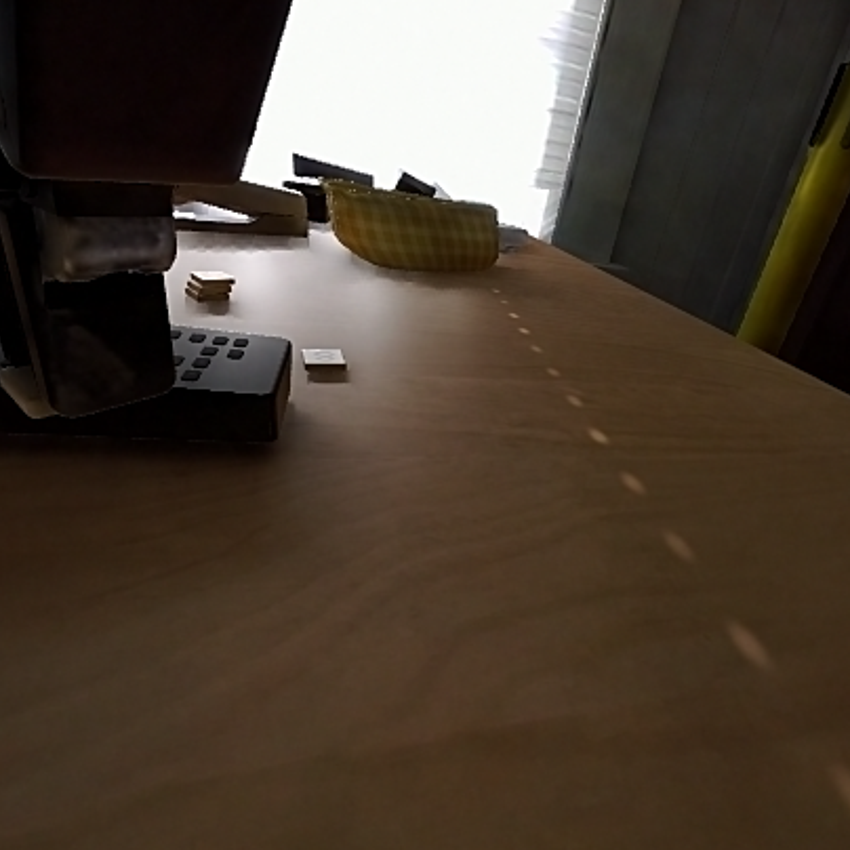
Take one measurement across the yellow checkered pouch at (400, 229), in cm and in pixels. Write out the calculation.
True size ≈ 15.8 cm
Edges: (330, 218), (498, 246)
Size in the image = sqrt((498 - 330)^2 + (246 - 218)^2) = 170 px
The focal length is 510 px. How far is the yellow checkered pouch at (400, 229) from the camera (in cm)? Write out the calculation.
Distance = focal length * true size / size in the image = 510 * 15.8 / 170 = 47.4 cm
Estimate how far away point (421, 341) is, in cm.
29.0
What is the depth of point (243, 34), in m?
0.061
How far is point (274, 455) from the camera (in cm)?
17.0
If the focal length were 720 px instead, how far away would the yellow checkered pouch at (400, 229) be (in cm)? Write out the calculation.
Distance = focal length * true size / size in the image = 720 * 15.8 / 170 = 66.9 cm
